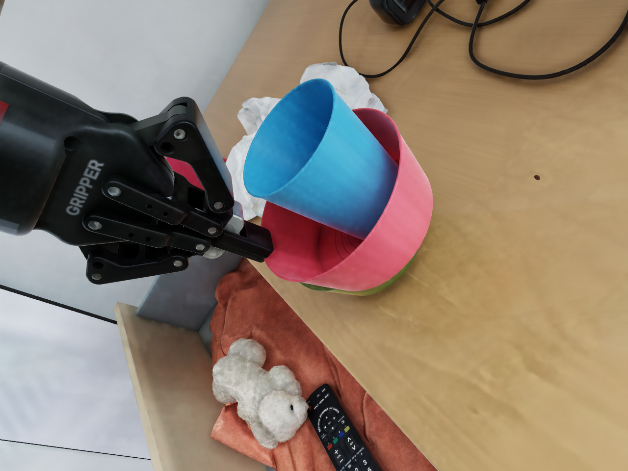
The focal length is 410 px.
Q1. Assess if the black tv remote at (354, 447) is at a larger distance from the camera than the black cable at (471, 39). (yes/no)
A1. Yes.

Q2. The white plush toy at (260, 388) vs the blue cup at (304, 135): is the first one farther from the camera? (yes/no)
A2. Yes.

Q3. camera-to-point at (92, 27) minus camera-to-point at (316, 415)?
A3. The point at (92, 27) is 15.9 centimetres farther back.

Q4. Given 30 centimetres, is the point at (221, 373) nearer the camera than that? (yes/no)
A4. No.

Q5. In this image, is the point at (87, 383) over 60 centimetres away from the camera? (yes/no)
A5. Yes.

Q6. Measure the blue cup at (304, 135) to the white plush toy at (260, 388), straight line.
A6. My estimate is 43.7 centimetres.

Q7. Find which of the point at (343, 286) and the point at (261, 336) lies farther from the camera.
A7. The point at (261, 336) lies farther out.

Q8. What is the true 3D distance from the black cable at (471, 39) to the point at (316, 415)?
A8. It comes to 48.9 centimetres.

